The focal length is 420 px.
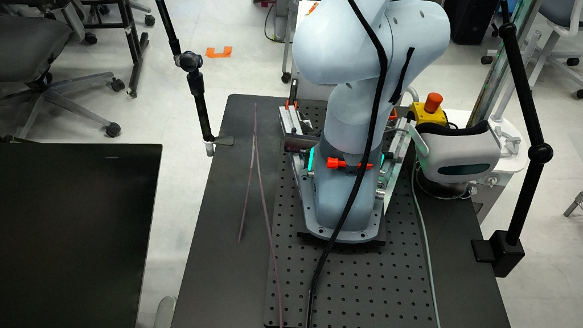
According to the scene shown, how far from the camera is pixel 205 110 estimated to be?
0.960 metres

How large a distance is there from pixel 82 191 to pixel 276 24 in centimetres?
216.9

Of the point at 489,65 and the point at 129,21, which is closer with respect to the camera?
the point at 129,21

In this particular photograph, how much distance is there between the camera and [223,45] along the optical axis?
103.45 inches

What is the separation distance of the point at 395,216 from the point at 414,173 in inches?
6.02

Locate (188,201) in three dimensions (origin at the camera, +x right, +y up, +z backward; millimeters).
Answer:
(-441, -161, -1784)

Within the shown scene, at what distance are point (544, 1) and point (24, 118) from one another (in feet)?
8.631

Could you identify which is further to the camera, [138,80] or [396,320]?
[138,80]

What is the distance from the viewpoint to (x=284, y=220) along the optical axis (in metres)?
0.867

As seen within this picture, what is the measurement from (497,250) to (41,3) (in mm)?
2167

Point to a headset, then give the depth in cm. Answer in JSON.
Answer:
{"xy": [449, 151], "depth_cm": 84.1}

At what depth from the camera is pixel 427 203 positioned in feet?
3.047

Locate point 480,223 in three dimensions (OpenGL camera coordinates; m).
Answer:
(0.727, -0.229, -1.611)

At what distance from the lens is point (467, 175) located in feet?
2.899

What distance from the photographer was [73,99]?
220.2cm

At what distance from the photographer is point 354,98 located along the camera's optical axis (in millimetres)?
701

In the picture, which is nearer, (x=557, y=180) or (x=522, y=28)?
(x=522, y=28)

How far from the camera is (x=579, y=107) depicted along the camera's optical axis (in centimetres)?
236.6
